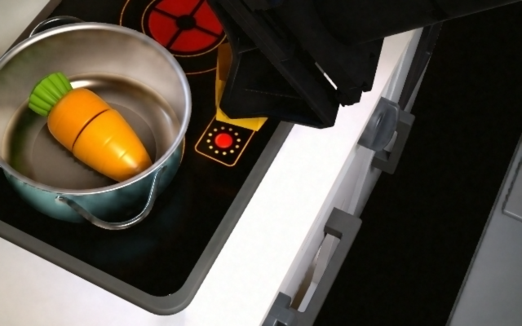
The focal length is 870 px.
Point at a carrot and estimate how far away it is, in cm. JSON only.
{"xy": [103, 143], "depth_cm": 50.6}
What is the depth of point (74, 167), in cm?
53.5
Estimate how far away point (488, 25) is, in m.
1.369
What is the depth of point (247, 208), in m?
0.533
